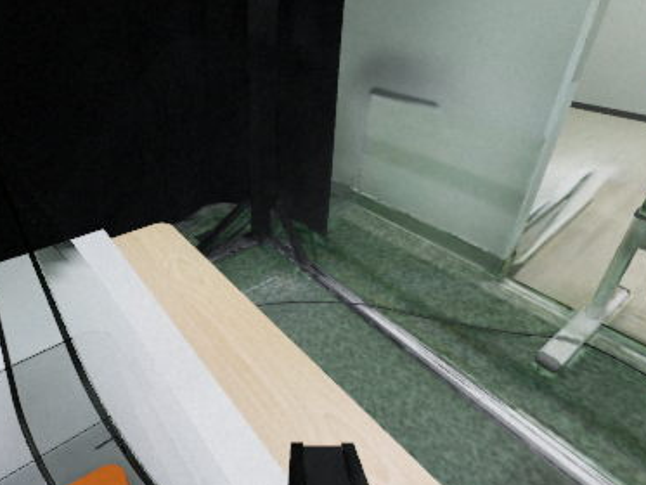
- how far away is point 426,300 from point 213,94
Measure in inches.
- It comes to 42.7 inches.
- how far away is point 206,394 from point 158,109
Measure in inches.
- It comes to 47.4 inches.
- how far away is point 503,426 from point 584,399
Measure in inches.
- It comes to 10.6 inches.
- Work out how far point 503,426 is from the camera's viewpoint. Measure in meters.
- I'd say 1.071 meters.
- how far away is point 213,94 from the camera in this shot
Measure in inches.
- 57.8 inches from the camera.
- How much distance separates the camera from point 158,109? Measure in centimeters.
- Looks like 130.4 centimeters.
